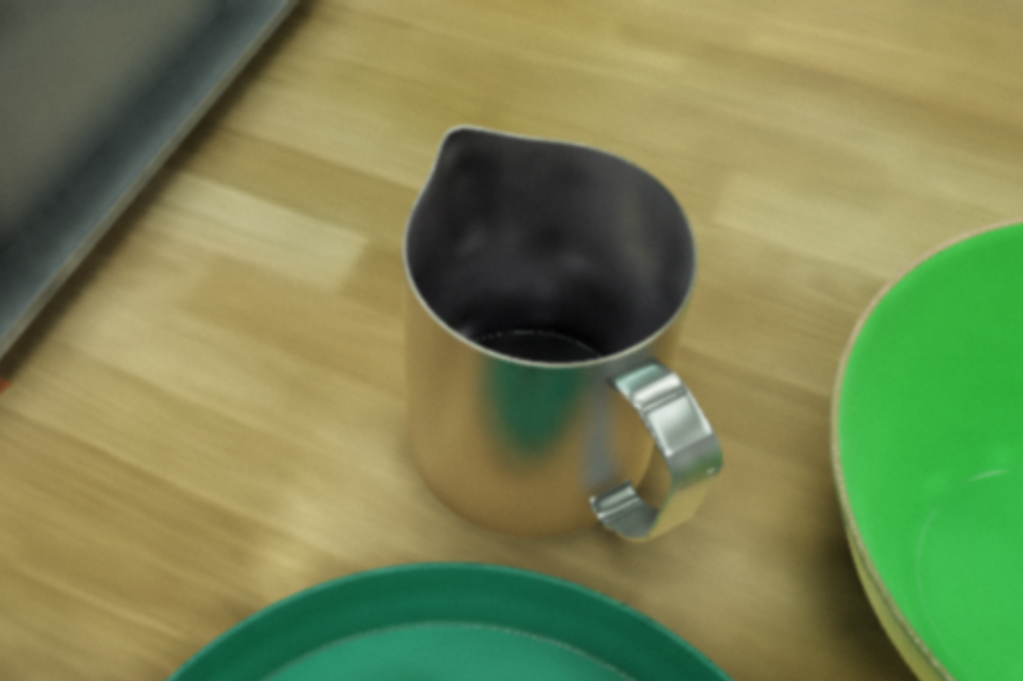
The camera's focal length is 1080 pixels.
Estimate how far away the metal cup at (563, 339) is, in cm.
29.1
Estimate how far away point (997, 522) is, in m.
0.301
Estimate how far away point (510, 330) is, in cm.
34.2
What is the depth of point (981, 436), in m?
0.307
